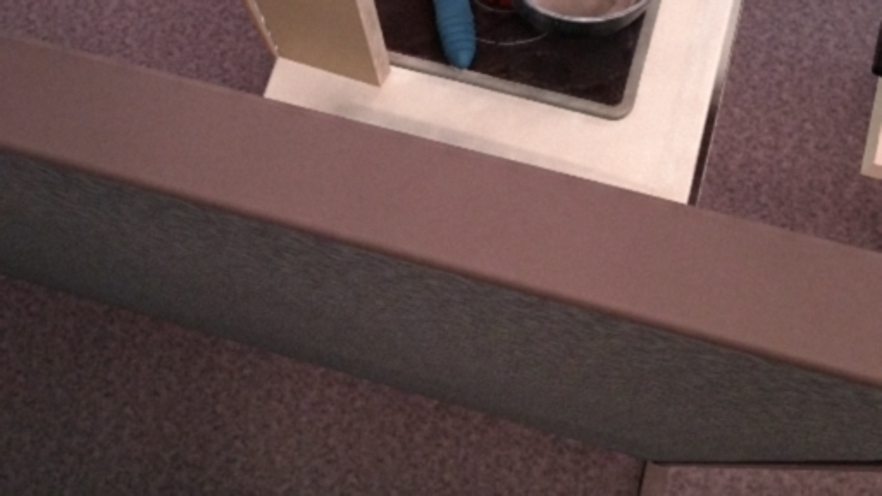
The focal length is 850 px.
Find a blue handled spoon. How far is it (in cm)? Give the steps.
Position in the image: (453, 40)
Opposite edges: (439, 36), (475, 33)
Size in pixels = sqrt((475 - 439)^2 + (36 - 33)^2) = 36 px
Real size ≈ 2.3 cm
Depth = focal length * real size / size in pixels = 850 * 2.3 / 36 = 54.3 cm
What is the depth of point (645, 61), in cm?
55.4
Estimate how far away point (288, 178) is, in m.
0.30
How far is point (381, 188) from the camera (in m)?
0.30
